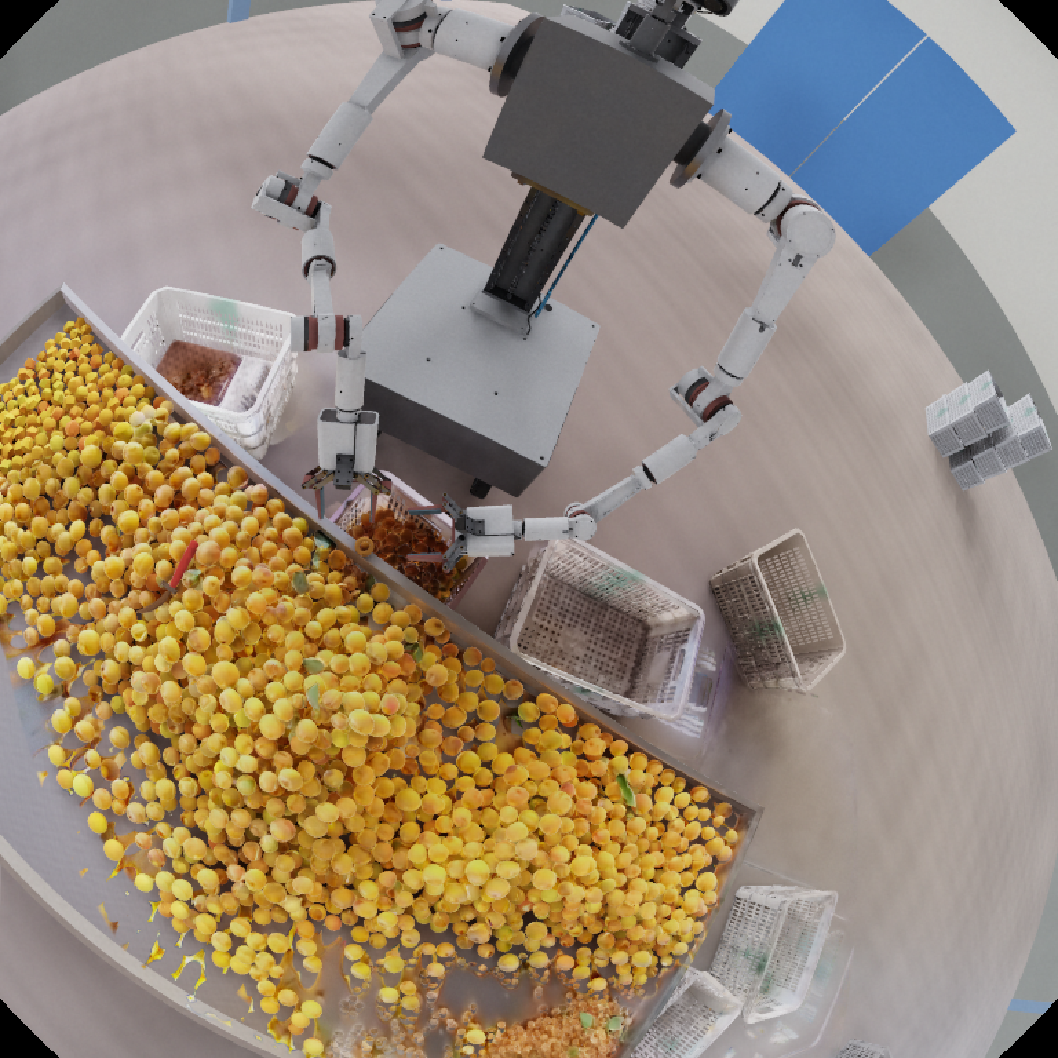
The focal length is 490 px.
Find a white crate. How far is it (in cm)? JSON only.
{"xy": [750, 945], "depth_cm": 113.6}
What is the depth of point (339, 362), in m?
0.578
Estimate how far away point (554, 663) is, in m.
1.406
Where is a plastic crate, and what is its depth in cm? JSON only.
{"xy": [750, 605], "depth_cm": 155.9}
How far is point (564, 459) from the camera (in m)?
1.657
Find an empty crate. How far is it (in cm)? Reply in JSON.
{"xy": [620, 699], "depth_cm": 115.3}
